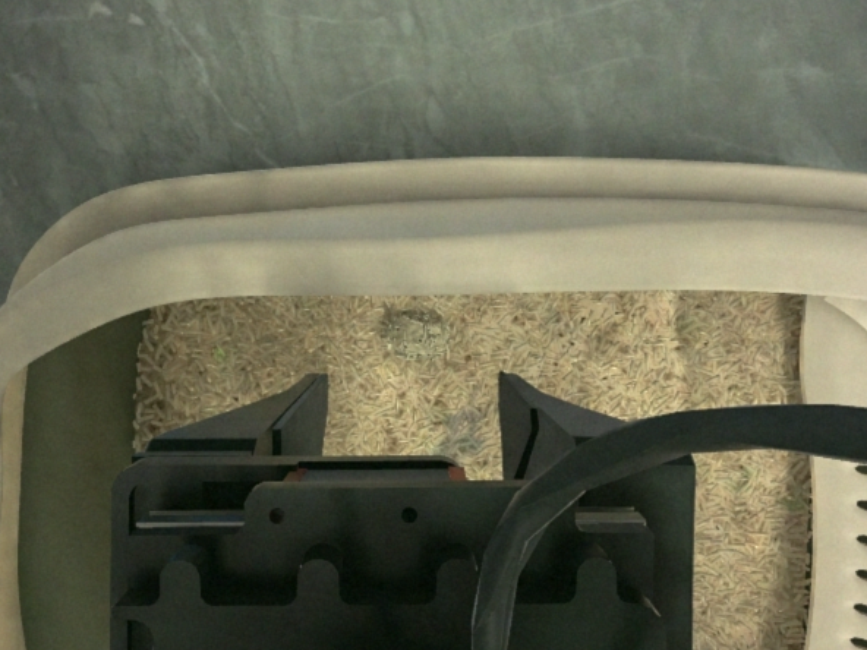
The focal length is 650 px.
(1) As seen by the hand camera, should the hand move up or down to line up on the point at [754, 10]?
Solution: Nudge it up.
(2) As seen by the hand camera, should the hand move up or down to line up on the point at [790, 308]?
Solution: Nudge it up.
(3) As seen by the hand camera, should the hand move up or down to line up on the point at [677, 114]?
Solution: Nudge it up.
